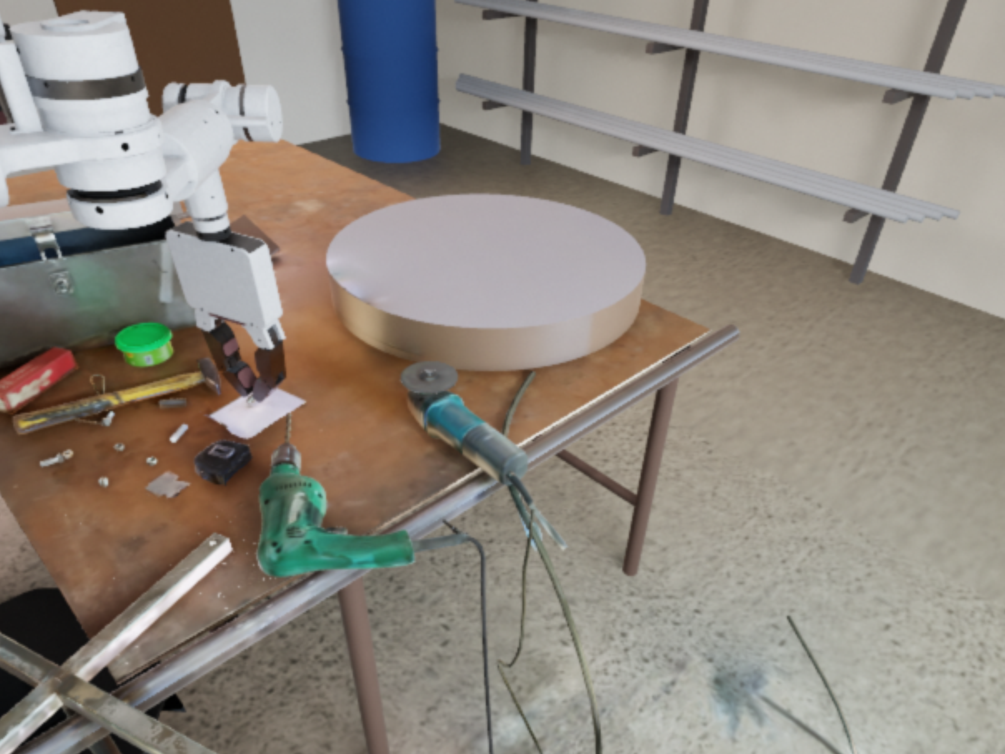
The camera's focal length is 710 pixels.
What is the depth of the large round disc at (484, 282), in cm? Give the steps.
Physical span ≈ 63.4 cm
Edge pixels: (329, 282), (643, 282)
Span in the image = 643 − 329 = 314 px
Distance = focal length × physical span / span in the image = 710 × 63.4 / 314 = 143.4 cm
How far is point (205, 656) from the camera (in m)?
0.848
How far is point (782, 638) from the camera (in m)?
1.775
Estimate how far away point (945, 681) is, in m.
1.699
